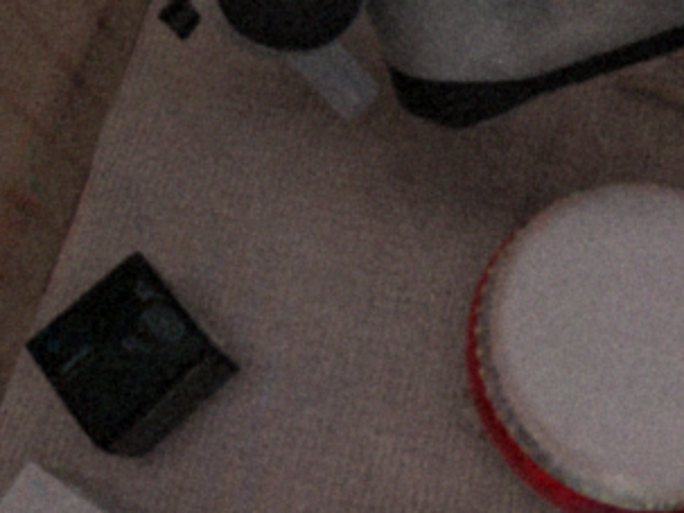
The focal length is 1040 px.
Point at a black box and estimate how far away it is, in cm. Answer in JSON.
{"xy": [138, 369], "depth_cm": 76.9}
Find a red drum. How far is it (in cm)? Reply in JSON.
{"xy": [655, 389], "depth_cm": 65.9}
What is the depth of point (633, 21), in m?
0.475
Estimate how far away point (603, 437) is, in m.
0.651
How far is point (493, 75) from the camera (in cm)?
55.0
